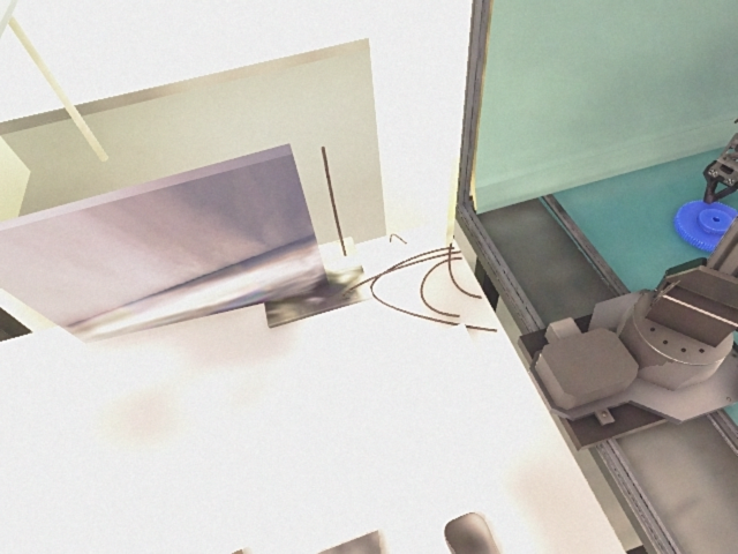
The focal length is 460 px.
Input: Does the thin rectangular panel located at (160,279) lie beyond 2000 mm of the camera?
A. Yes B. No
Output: B
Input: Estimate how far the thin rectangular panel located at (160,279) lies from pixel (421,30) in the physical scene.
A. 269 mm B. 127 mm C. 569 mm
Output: C
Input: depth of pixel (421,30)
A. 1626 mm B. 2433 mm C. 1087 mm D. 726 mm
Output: D
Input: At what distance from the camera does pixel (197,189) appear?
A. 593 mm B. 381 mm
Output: A
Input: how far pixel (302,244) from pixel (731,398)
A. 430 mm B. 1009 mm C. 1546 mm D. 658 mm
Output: D
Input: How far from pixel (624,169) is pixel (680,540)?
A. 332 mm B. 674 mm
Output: B
